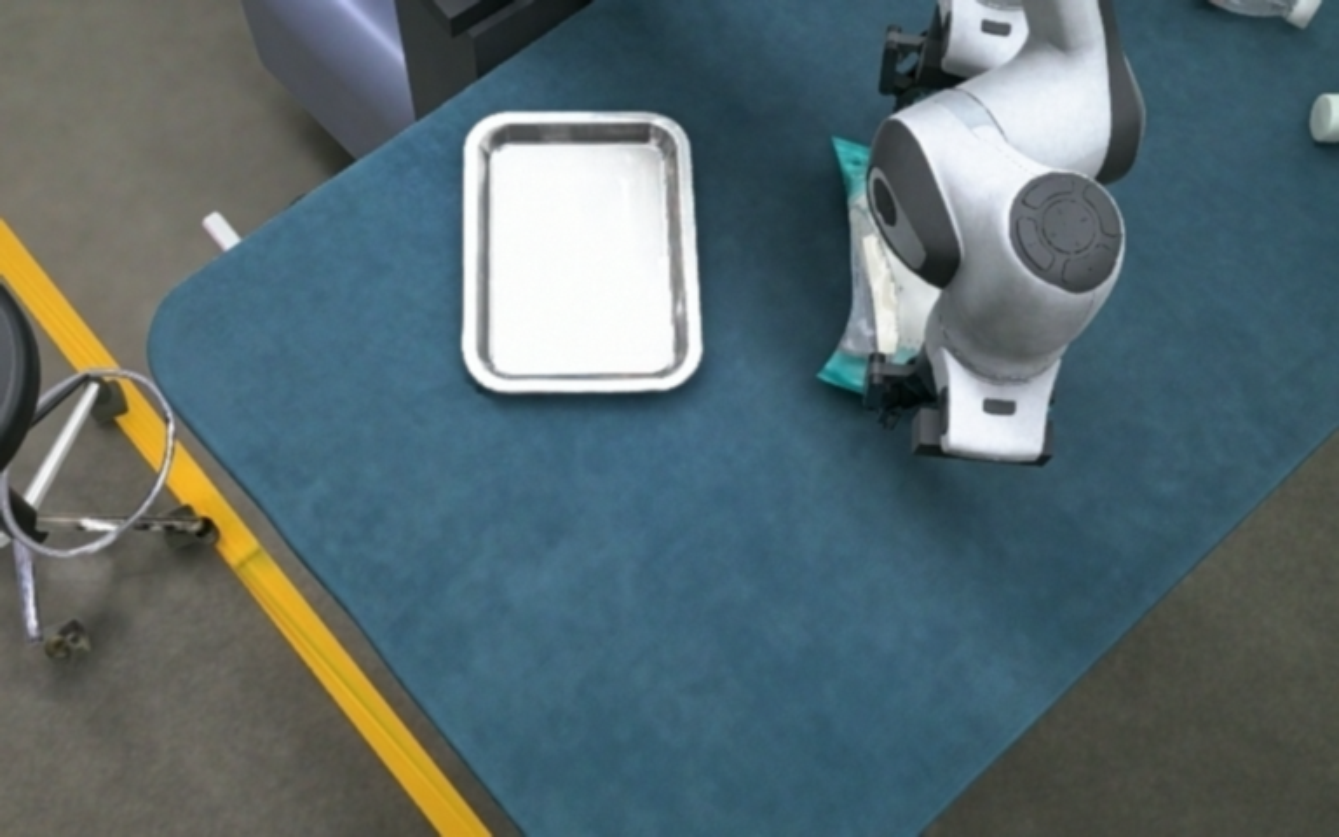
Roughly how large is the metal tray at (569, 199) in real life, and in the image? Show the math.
Real span ≈ 18.9 cm
Opposite edges: (463, 251), (695, 251)
Apparent span = 695 - 463 = 232 px
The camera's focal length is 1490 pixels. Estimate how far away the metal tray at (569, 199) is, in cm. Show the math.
Distance = focal length * real span / apparent span = 1490 * 18.9 / 232 = 121.4 cm
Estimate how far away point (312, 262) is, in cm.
122.6
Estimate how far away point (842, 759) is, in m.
1.095
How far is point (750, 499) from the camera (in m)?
1.168
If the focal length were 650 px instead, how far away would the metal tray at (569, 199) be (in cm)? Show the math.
Distance = focal length * real span / apparent span = 650 * 18.9 / 232 = 53.0 cm
